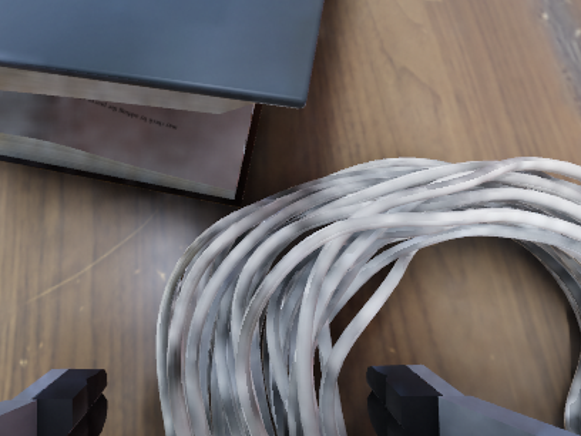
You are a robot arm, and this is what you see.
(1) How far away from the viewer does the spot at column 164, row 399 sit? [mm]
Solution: About 84 millimeters from the camera.
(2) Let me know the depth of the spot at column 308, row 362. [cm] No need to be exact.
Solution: The camera is 8 centimeters from the spot at column 308, row 362.
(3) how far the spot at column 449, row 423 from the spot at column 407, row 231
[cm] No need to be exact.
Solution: I get 5 centimeters.
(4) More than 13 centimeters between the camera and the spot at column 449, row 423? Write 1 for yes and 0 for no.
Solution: 0
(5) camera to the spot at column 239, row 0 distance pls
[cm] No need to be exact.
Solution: Its depth is about 6 centimeters.
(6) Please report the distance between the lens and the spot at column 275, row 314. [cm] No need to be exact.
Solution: It's 9 centimeters away.
